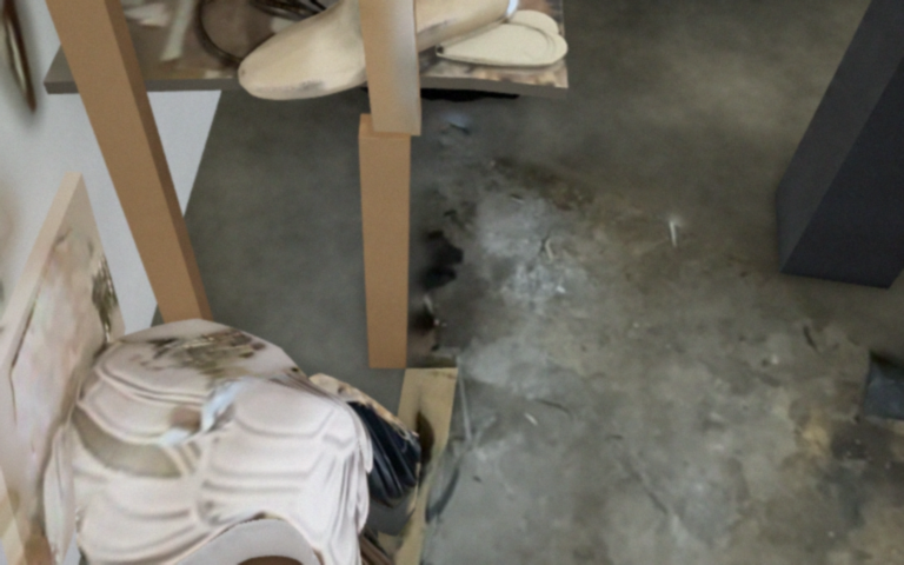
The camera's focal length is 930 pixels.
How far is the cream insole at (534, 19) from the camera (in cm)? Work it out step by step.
Actual span ~ 4.4 cm
Endpoints: (512, 15), (558, 25)
Span in the image = sqrt((558 - 512)**2 + (25 - 15)**2) = 47 px
Depth = focal length * actual span / span in the image = 930 * 4.4 / 47 = 87.1 cm
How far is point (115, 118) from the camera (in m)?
0.797
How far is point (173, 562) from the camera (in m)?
0.776
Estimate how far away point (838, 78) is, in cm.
110.5
